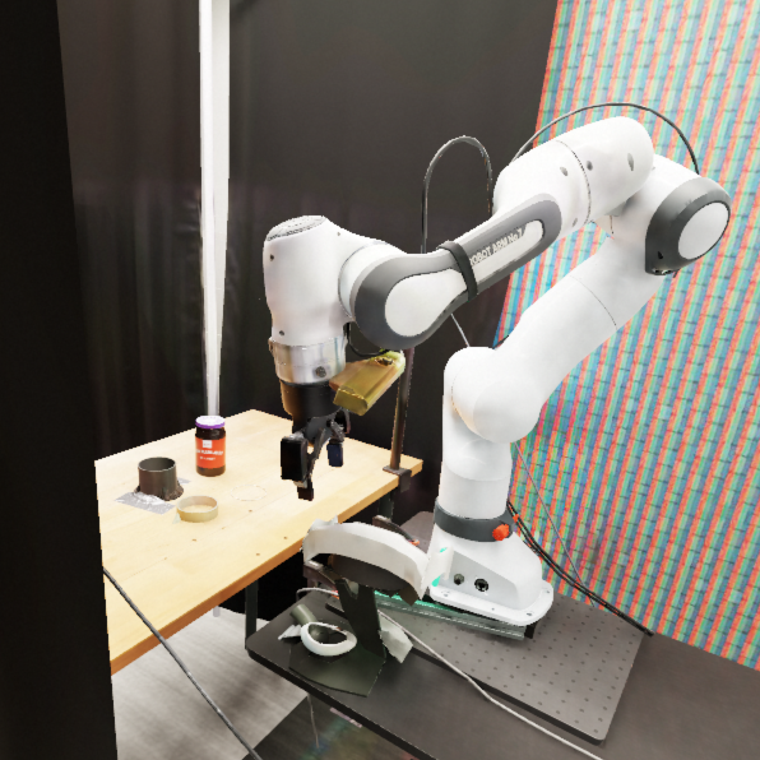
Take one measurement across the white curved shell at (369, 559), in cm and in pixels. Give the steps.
True size ~ 19.1 cm
Opposite edges: (302, 541), (435, 578)
Size in pixels = sqrt((435 - 302)**2 + (578 - 541)**2) = 138 px
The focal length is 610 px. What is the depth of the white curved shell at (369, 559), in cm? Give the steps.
Distance from the camera = focal length * true size / size in pixels = 610 * 19.1 / 138 = 84.4 cm
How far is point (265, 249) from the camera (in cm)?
67.9
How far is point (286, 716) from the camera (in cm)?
188.6
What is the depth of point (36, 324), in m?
0.339
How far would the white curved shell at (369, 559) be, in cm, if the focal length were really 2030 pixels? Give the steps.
Distance from the camera = focal length * true size / size in pixels = 2030 * 19.1 / 138 = 281.0 cm
